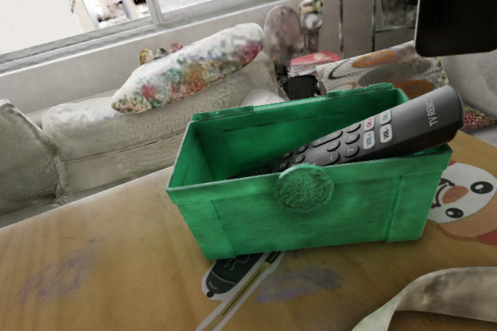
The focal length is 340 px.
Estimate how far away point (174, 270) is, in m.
0.21
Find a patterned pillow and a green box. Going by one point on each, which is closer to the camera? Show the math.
Patterned pillow: pixel (191, 77), depth ≈ 137.0 cm
Green box: pixel (279, 209), depth ≈ 18.2 cm
Depths: 18.2 < 137.0
Answer: green box
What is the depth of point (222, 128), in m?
0.23
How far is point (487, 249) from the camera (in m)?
0.18
